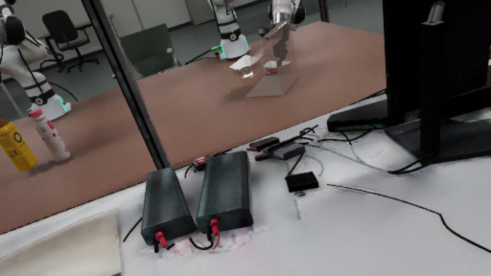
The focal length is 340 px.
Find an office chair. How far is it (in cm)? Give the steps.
Position in the image: (144, 50)
Edge pixels: (143, 29), (157, 72)
Size in the image = √((157 - 143)² + (72 - 29)²) = 45 px
Real size ≈ 37.3 cm
Depth = focal length × real size / size in the image = 340 × 37.3 / 45 = 281.8 cm
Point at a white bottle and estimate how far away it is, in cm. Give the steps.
Position in the image: (58, 152)
Edge pixels: (38, 116), (64, 159)
Size in the image = √((64 - 38)² + (159 - 116)²) = 50 px
Real size ≈ 18.4 cm
Depth = focal length × real size / size in the image = 340 × 18.4 / 50 = 125.1 cm
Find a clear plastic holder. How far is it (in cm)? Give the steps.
Position in the image: (276, 36)
Edge pixels: (262, 37), (273, 95)
Size in the image = √((273 - 262)² + (95 - 37)²) = 59 px
Real size ≈ 23.6 cm
Depth = focal length × real size / size in the image = 340 × 23.6 / 59 = 136.0 cm
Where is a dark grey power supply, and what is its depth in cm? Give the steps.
Position in the image: (171, 217)
Edge pixels: (143, 211), (184, 198)
Size in the image = √((184 - 143)² + (211 - 198)²) = 43 px
Real size ≈ 10.2 cm
Depth = focal length × real size / size in the image = 340 × 10.2 / 43 = 80.7 cm
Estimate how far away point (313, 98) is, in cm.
124.2
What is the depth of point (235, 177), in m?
0.832
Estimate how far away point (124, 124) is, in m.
1.483
